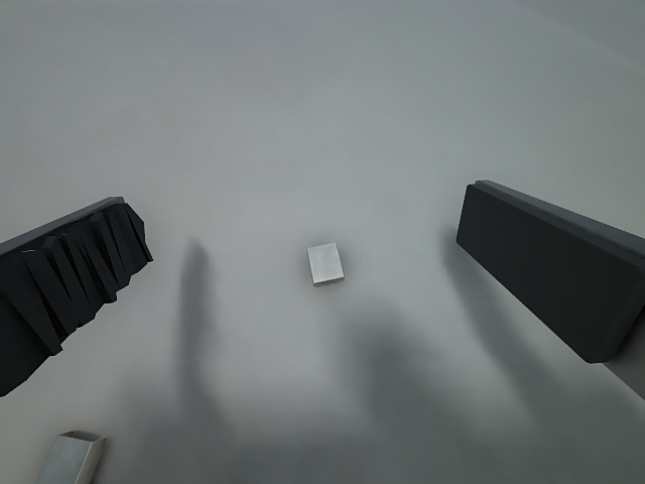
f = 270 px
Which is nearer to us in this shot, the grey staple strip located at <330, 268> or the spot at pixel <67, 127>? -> grey staple strip located at <330, 268>
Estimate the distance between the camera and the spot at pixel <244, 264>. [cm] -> 11
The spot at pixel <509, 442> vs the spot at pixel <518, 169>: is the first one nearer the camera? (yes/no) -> yes
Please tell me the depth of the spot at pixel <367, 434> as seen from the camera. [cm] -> 9
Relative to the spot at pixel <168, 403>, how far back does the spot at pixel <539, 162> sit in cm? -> 4
